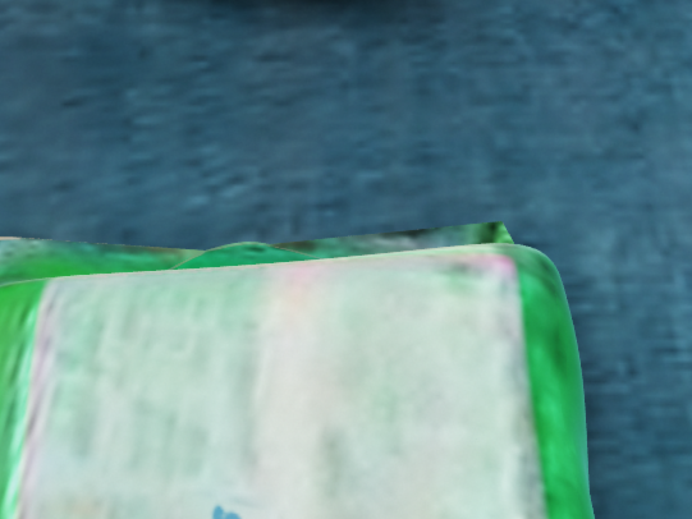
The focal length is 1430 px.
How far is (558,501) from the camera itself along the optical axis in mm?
153

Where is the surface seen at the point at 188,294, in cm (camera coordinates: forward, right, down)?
(16.9, -1.9, 0.4)

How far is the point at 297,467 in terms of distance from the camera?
15.3cm

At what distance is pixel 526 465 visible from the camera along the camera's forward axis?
154 mm

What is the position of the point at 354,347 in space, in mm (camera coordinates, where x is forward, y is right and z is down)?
(162, 1, 10)

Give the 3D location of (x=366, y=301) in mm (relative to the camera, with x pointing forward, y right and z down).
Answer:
(167, 2, 5)

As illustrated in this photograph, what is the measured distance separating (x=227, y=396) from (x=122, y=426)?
12mm

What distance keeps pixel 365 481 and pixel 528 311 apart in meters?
0.031

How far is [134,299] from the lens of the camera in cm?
16.8

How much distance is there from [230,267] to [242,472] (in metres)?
0.031

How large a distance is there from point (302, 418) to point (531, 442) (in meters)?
0.025

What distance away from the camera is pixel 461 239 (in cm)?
20.4

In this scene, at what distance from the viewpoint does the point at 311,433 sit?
15.5 centimetres

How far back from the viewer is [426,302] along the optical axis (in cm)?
16.7

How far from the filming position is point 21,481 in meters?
0.154

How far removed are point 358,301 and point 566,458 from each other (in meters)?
0.030

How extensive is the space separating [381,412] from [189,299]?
0.028 metres

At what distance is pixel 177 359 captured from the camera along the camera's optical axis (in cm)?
16.2
